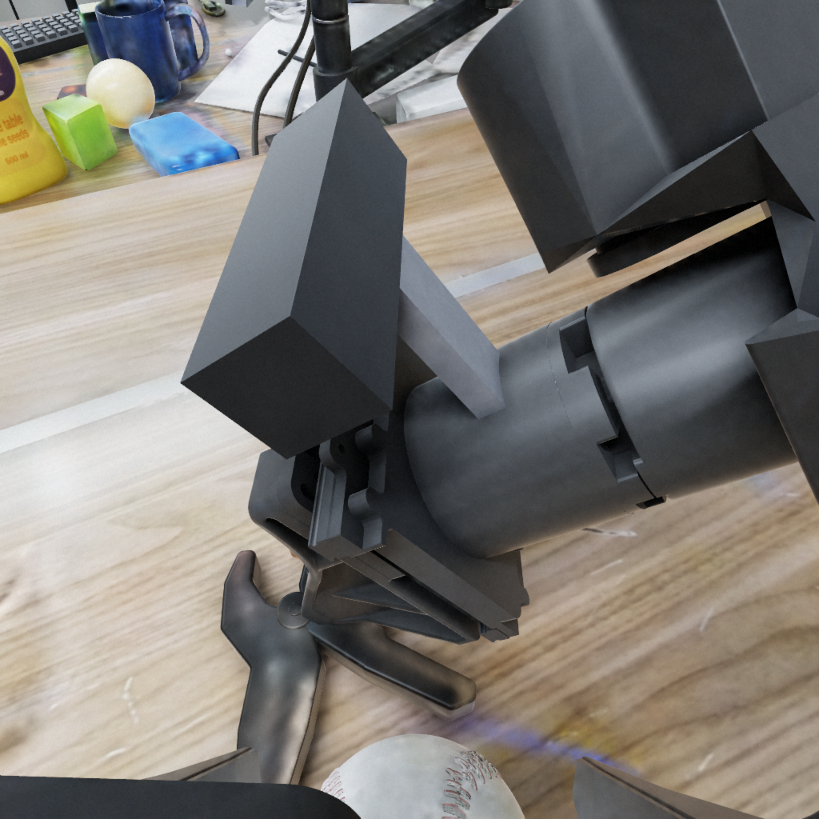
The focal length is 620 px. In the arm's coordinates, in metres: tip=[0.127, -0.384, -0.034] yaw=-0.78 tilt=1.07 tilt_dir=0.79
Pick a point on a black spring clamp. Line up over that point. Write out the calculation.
Black spring clamp: pixel (269, 714)
Going straight down, the gripper lands at: (416, 799)
Error right in the picture ~ -0.057 m
Error up in the picture ~ 0.035 m
Picture right, in the arm's axes = (cos(yaw), sin(yaw)) = (cos(-0.78), sin(-0.78)) = (0.711, -0.703)
Picture up, in the arm's axes = (-sin(yaw), cos(yaw)) = (0.703, 0.711)
Move = error right * picture right + error up * picture up = -0.057 * (0.711, -0.703) + 0.035 * (0.703, 0.711) = (-0.016, 0.065) m
Goal = tip + move = (0.127, -0.384) + (-0.016, 0.065) = (0.111, -0.319) m
Distance to move = sqrt((-0.016)**2 + 0.065**2) = 0.067 m
Lined up to begin with (within 0.02 m)? 0.067 >= 0.02, so no
